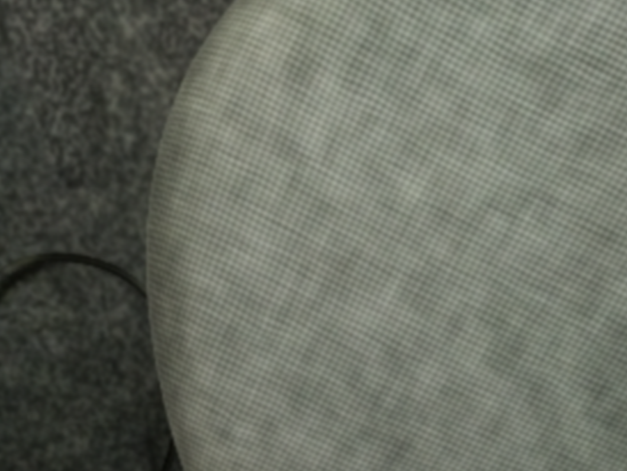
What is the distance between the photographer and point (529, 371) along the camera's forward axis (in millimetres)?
350

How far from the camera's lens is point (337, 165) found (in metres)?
0.34

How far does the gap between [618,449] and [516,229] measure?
89 mm

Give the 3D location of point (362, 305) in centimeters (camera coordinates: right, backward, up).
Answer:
(1.7, -35.3, -2.4)

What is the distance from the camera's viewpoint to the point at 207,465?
14.94 inches

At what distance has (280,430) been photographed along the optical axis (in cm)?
36.9

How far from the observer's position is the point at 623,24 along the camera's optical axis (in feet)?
1.08

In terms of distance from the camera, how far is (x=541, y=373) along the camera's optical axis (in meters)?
0.35

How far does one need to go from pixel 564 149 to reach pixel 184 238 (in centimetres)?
13.3

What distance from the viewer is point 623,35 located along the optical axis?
330 millimetres

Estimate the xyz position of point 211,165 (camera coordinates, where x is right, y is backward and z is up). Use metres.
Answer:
(-0.033, -0.349, 0.023)

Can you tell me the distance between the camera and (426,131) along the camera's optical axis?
1.115 feet

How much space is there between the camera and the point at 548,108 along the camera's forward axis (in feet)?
1.10

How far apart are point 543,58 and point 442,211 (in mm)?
60

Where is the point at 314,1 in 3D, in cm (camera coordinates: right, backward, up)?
(0.1, -33.6, 7.4)
